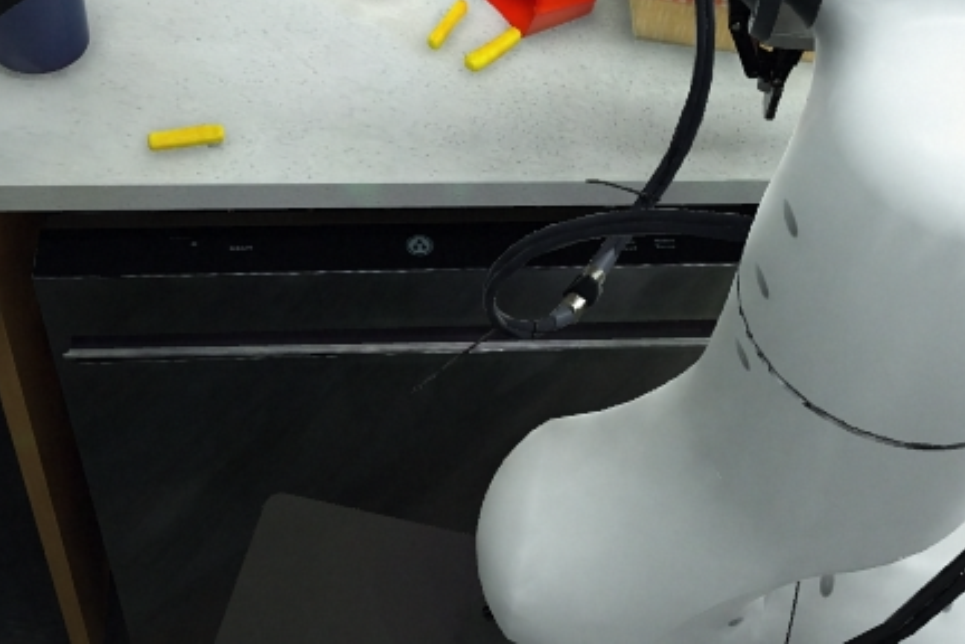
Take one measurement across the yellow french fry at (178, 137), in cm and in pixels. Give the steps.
True span ≈ 5.2 cm
Edges: (147, 142), (222, 132)
Span in pixels = √((222 - 147)² + (142 - 132)²) = 76 px
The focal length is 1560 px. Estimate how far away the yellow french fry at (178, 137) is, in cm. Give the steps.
Distance = focal length · true span / span in pixels = 1560 · 5.2 / 76 = 106.7 cm
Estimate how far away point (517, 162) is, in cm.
114.3
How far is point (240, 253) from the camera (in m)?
1.141
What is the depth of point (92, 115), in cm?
112.3
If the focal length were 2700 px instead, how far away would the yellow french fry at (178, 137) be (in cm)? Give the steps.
Distance = focal length · true span / span in pixels = 2700 · 5.2 / 76 = 184.7 cm
